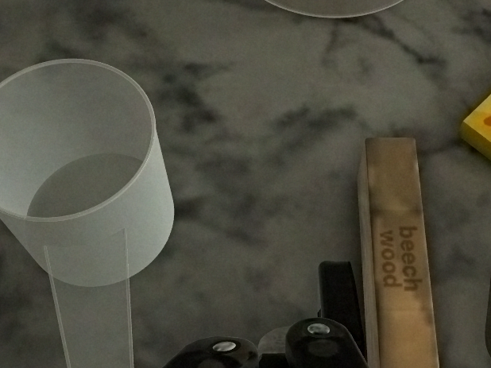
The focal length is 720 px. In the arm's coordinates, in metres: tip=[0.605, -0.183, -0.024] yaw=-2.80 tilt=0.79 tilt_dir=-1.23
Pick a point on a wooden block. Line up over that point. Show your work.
Wooden block: pixel (382, 244)
Where the gripper would land: (406, 316)
Error right in the image ≈ -0.005 m
Error up in the image ≈ 0.020 m
Image right, in the arm's axes = (cos(yaw), sin(yaw)) = (cos(-2.80), sin(-2.80)) = (-0.942, -0.335)
Image up, in the arm's axes = (-sin(yaw), cos(yaw)) = (0.335, -0.942)
Move = error right × image right + error up × image up = -0.005 × (-0.942, -0.335) + 0.020 × (0.335, -0.942) = (0.011, -0.017) m
New position = tip + move = (0.605, -0.183) + (0.011, -0.017) = (0.616, -0.200) m
Length of the move = √(0.011² + (-0.017)²) = 0.02025 m
Already lined up (within 0.02 m)? 0.02025 ≥ 0.02, so no
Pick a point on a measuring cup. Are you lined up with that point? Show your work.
Measuring cup: pixel (98, 192)
Where the gripper would land: (406, 316)
Error right in the image ≈ -0.088 m
Error up in the image ≈ 0.046 m
Image right, in the arm's axes = (cos(yaw), sin(yaw)) = (cos(-2.80), sin(-2.80)) = (-0.942, -0.335)
Image up, in the arm's axes = (-sin(yaw), cos(yaw)) = (0.335, -0.942)
Move = error right × image right + error up × image up = -0.088 × (-0.942, -0.335) + 0.046 × (0.335, -0.942) = (0.098, -0.014) m
New position = tip + move = (0.605, -0.183) + (0.098, -0.014) = (0.703, -0.197) m
Length of the move = √(0.098² + (-0.014)²) = 0.099 m
Lined up (within 0.02 m)? 0.099 ≥ 0.02, so no
